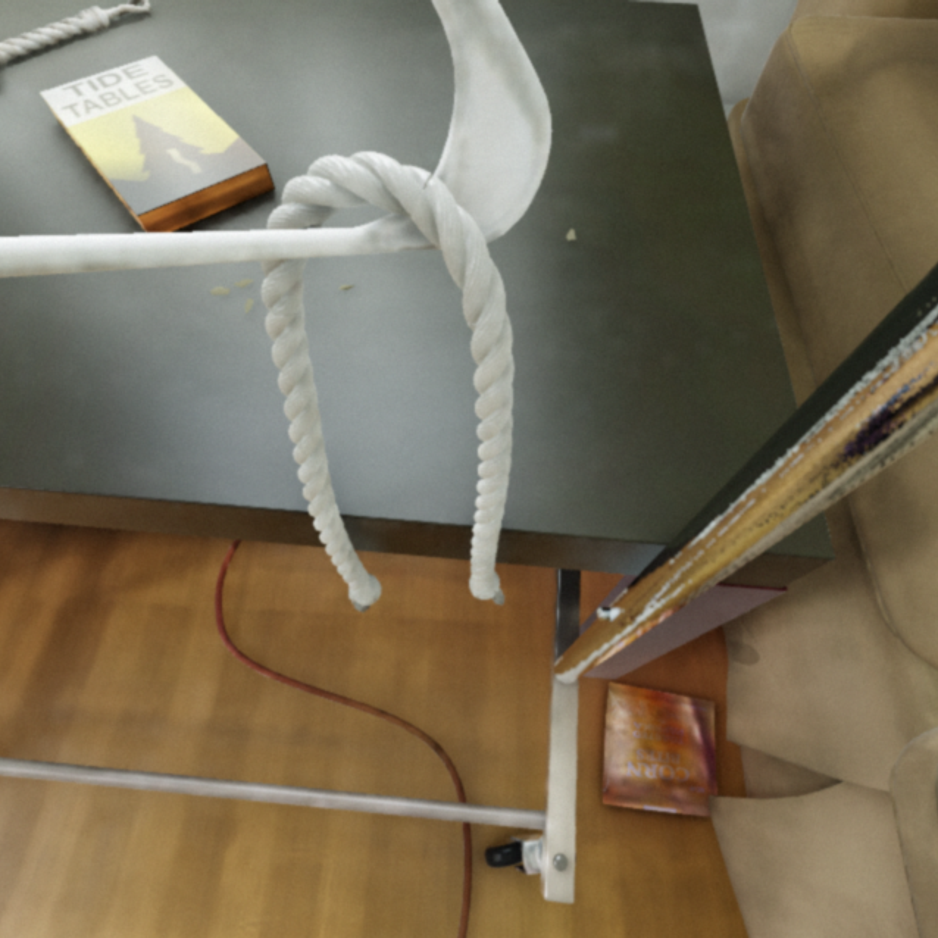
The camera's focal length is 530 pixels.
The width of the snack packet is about 12.3 centimetres.
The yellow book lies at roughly 36.3 centimetres from the camera.
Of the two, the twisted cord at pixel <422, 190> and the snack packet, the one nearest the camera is the twisted cord.
